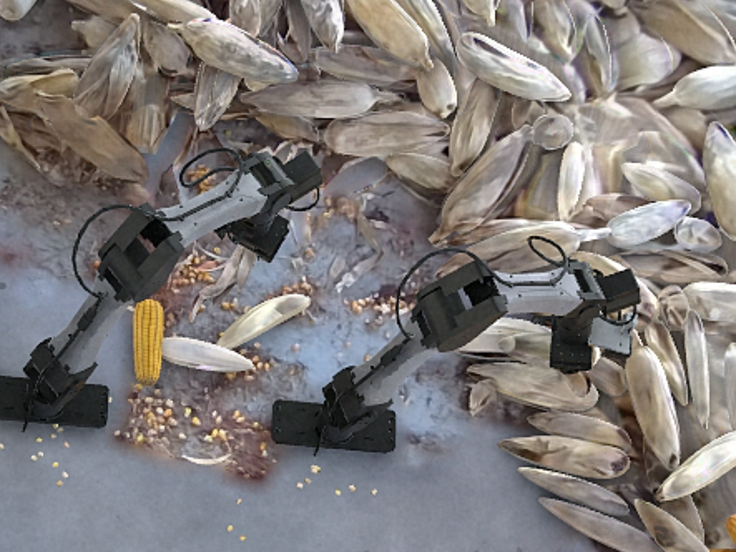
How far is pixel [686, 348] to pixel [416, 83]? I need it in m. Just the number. 0.65
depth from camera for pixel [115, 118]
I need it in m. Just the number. 4.59
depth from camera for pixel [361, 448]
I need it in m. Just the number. 4.43
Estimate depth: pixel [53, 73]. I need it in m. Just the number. 4.57
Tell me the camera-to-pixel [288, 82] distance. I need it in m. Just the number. 4.57
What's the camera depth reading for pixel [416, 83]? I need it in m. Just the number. 4.71
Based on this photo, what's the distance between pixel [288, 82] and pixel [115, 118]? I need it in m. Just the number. 0.29
